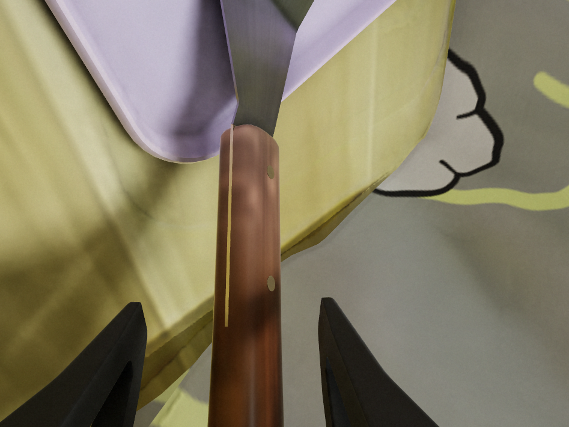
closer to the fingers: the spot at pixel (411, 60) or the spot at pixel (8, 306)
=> spot at pixel (8, 306)
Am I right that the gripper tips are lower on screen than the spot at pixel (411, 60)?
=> yes
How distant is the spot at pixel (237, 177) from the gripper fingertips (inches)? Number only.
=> 1.5
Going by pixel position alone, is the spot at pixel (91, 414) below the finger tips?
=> yes
